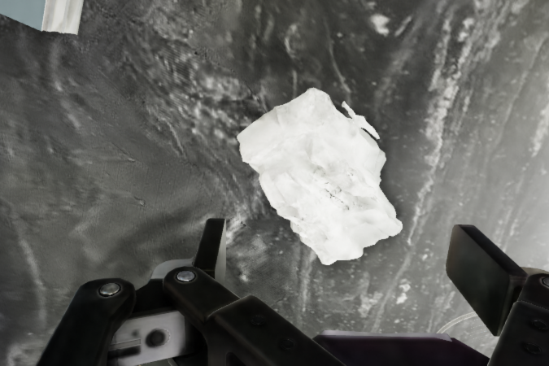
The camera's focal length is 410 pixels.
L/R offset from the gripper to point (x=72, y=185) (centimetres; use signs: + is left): 17.1
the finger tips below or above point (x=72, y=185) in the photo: below
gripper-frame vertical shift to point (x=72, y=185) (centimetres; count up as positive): -3.1
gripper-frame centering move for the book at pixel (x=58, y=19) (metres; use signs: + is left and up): 0.153, 0.085
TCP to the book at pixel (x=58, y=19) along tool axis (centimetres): 11.4
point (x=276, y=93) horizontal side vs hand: left
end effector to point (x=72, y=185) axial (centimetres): 13.7
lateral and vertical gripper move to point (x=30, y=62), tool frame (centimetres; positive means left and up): 18.8, 5.9
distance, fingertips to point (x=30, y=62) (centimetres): 24.2
